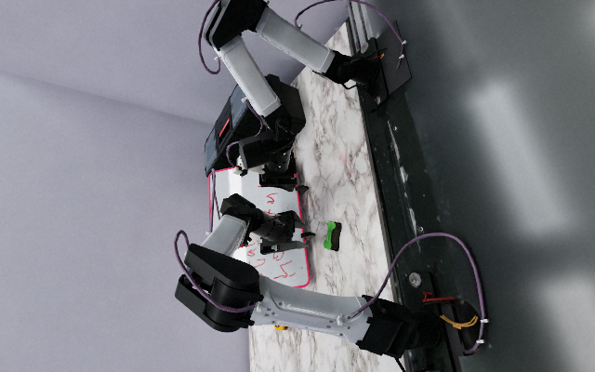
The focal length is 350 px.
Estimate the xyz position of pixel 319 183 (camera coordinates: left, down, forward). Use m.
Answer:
(-0.065, -0.007, 1.045)

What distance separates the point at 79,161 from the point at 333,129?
872mm

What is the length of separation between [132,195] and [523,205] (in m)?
1.18

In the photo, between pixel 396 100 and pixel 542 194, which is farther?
pixel 396 100

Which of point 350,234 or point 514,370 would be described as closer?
point 514,370

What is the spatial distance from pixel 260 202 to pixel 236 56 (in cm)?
49.0

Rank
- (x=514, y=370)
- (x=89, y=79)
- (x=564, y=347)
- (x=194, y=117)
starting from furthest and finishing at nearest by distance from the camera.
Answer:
1. (x=194, y=117)
2. (x=89, y=79)
3. (x=514, y=370)
4. (x=564, y=347)

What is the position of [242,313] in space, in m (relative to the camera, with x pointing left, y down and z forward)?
(0.085, 0.197, 0.543)

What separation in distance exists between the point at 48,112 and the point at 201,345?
94.9 cm

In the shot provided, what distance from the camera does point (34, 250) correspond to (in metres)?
1.05

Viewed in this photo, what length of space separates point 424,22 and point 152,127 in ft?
3.49

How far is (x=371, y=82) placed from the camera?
2.909 ft

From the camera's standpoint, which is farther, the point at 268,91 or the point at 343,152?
the point at 343,152

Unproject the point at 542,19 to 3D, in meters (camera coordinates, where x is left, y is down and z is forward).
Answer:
(-0.398, -0.271, 0.574)

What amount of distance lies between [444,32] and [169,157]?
3.488 ft

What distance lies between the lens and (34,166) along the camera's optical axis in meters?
1.13

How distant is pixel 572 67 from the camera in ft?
1.73

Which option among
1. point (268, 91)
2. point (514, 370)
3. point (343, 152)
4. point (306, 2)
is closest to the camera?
point (514, 370)

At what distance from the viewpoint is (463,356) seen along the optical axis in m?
0.60

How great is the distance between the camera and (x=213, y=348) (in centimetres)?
120.0

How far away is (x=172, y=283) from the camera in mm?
1216

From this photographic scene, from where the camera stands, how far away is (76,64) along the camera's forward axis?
46.89 inches

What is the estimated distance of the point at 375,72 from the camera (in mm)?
871
